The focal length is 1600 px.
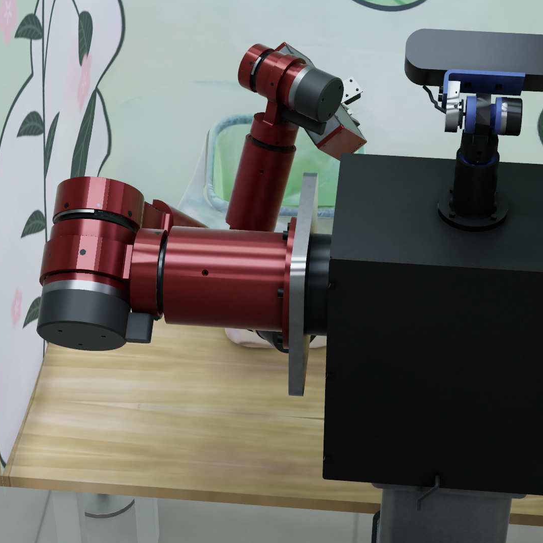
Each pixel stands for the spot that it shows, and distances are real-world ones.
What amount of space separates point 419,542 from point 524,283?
1.387 feet

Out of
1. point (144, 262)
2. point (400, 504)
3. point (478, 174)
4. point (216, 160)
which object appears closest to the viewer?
point (478, 174)

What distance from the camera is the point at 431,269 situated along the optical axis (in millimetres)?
1575

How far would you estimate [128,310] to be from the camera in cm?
171.6

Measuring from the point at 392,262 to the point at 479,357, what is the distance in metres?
0.15

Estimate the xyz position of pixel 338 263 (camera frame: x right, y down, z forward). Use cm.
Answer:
(6.6, -0.8, 158.2)

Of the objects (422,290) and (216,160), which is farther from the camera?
(216,160)

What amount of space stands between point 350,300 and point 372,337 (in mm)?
53

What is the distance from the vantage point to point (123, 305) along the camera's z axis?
5.590ft

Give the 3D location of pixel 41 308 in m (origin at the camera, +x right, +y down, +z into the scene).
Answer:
(-0.245, 0.040, 1.701)

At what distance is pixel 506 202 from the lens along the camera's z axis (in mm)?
1638

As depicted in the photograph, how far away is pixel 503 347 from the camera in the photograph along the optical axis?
163.0 cm

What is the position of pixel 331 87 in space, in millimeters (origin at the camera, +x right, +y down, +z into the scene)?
(70, -216, 1875)

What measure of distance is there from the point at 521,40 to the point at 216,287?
1.327ft

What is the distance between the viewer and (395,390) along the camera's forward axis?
1.68 metres

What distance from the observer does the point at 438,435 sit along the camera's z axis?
171.9 cm

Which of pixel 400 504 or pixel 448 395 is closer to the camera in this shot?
pixel 448 395

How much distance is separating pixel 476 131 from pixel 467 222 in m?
0.10

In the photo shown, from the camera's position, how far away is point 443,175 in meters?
1.69

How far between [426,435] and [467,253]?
0.24m

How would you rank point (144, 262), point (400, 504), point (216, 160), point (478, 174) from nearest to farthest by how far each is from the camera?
point (478, 174) → point (144, 262) → point (400, 504) → point (216, 160)

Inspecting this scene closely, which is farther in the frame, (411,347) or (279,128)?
(279,128)

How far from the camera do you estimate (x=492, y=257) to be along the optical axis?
5.187 ft
